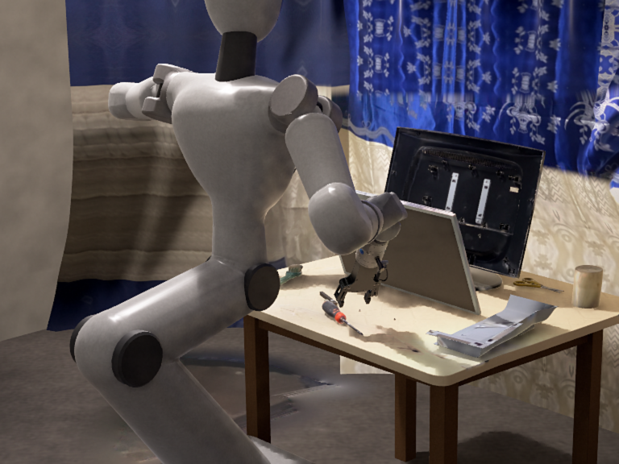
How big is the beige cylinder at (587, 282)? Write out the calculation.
Physical size ≈ 10.2 cm
Edges: (585, 308), (589, 265)
Size in pixels = √((589 − 585)² + (308 − 265)²) = 43 px
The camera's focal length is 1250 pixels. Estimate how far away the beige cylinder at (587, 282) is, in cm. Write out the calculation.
Distance = focal length × physical size ÷ size in pixels = 1250 × 10.2 ÷ 43 = 296.5 cm
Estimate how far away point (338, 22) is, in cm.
345.2
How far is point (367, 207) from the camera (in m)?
2.297
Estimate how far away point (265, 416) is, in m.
3.139
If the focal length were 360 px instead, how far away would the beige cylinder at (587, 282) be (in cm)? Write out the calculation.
Distance = focal length × physical size ÷ size in pixels = 360 × 10.2 ÷ 43 = 85.4 cm
